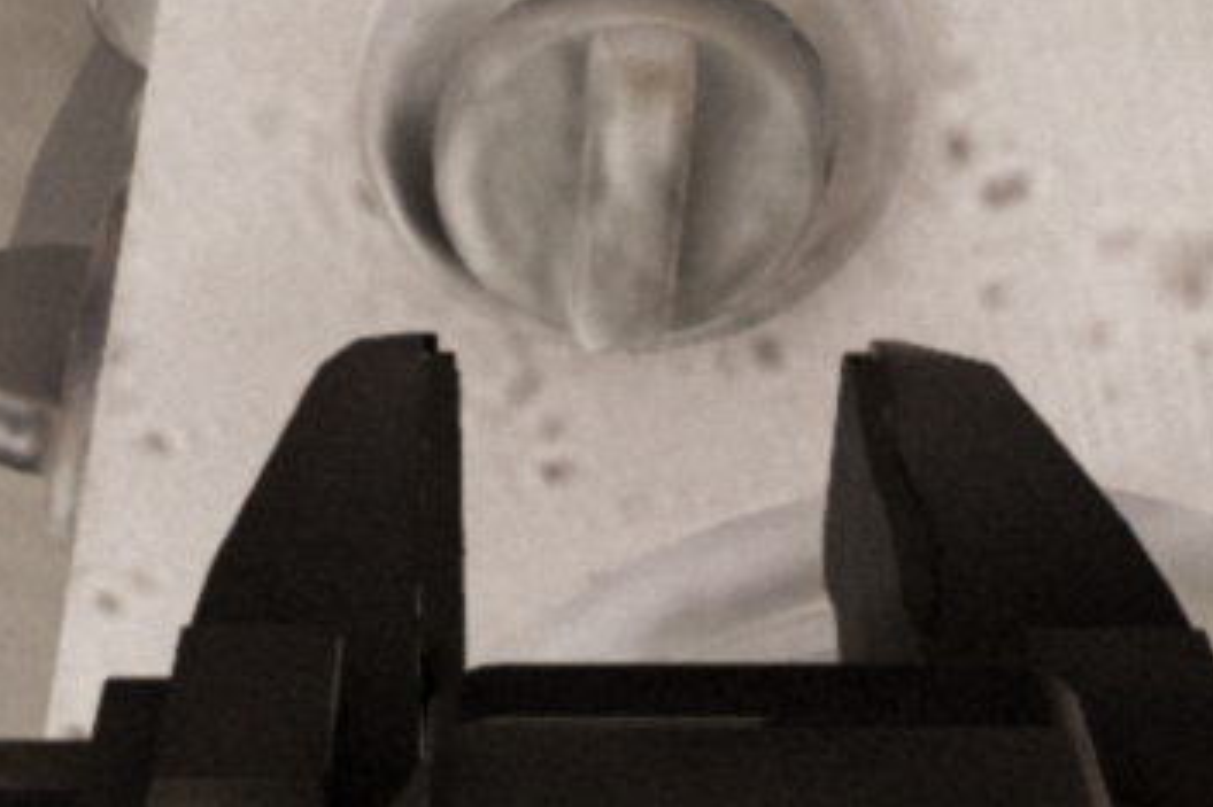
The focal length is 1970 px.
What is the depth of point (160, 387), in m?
0.209
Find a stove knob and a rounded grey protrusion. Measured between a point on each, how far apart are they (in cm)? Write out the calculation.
Stove knob: pixel (635, 125), depth ≈ 16.7 cm
Rounded grey protrusion: pixel (18, 394), depth ≈ 25.6 cm
Difference in the image plane ≈ 8.0 cm
Depth difference = 25.6 − 16.7 = 8.9 cm
Straight-line distance = √(difference in the image plane² + depth difference²) = √(8.0² + 8.9²) = 12.0 cm
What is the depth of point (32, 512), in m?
1.027
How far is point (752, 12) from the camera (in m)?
0.176
